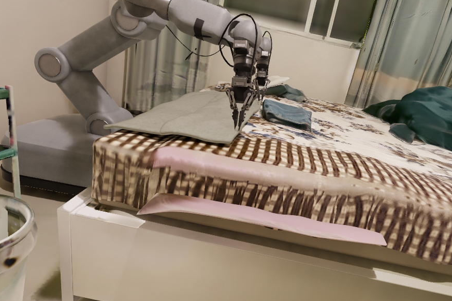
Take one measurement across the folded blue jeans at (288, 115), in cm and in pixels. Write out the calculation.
Physical size ≈ 22.0 cm
Edge pixels: (262, 109), (311, 121)
Size in pixels = sqrt((311 - 262)^2 + (121 - 109)^2) = 50 px
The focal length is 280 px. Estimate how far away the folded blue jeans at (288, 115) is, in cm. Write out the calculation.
Depth = focal length * physical size / size in pixels = 280 * 22.0 / 50 = 123.2 cm
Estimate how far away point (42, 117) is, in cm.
196.5
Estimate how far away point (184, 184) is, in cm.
67.4
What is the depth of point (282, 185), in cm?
65.9
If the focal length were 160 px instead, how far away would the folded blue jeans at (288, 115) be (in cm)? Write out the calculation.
Depth = focal length * physical size / size in pixels = 160 * 22.0 / 50 = 70.4 cm
